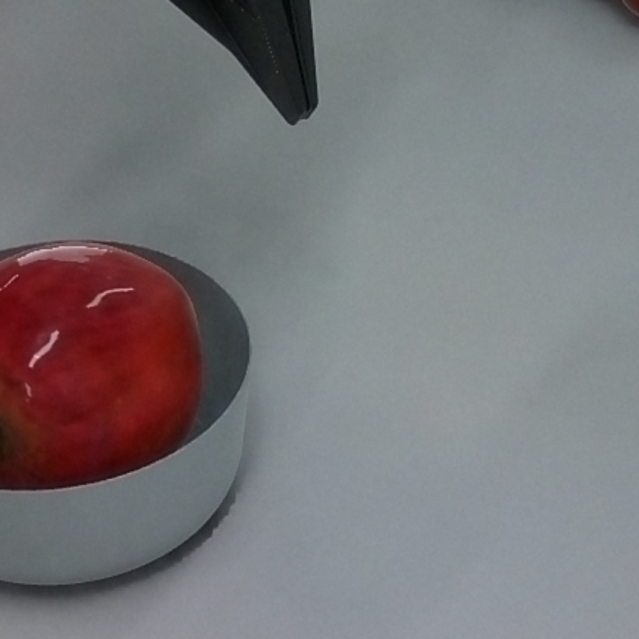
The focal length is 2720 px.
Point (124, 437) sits 77.8cm from the camera.
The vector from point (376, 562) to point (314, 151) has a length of 21.5cm.
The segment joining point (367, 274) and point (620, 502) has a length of 14.0cm.
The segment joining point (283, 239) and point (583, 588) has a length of 19.8cm.
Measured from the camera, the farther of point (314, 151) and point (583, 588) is point (314, 151).
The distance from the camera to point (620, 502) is 81.4cm.
